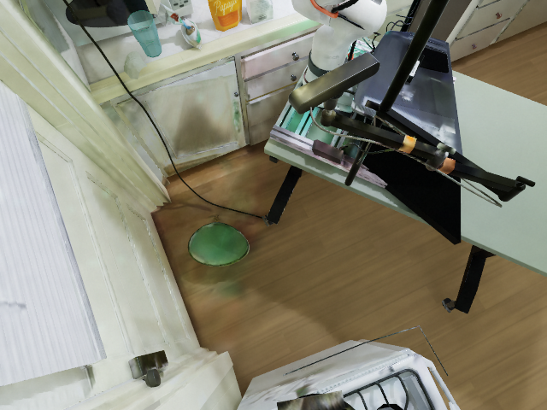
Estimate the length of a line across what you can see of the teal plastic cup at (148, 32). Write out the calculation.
Actual size ≈ 7.9 cm
Endpoints: (135, 37), (157, 30)
Size in pixels = sqrt((157 - 135)^2 + (37 - 30)^2) = 23 px
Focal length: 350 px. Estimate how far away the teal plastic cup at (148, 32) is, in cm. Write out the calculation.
Distance = focal length * actual size / size in pixels = 350 * 7.9 / 23 = 120.2 cm
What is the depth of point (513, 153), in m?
1.234
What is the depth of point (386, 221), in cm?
207.4
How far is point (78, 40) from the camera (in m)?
1.268
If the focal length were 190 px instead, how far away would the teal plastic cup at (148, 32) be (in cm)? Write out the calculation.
Distance = focal length * actual size / size in pixels = 190 * 7.9 / 23 = 65.3 cm
